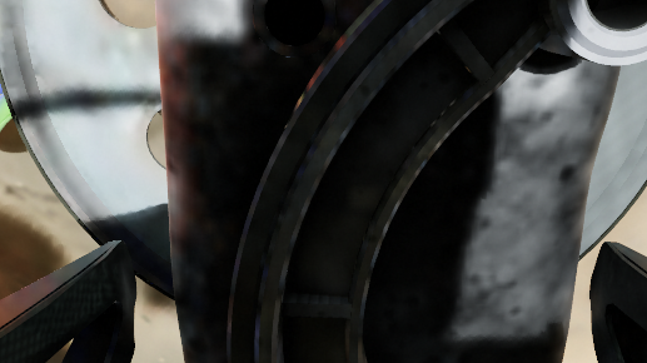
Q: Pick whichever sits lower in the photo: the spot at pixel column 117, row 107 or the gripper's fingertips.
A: The gripper's fingertips.
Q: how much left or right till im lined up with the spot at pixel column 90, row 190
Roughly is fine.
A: 3 inches to the left.
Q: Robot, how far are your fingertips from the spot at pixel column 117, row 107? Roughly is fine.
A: Approximately 3 inches.
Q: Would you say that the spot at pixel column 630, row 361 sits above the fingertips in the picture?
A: No.
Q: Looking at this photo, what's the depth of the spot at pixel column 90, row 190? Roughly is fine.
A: Approximately 6 inches.
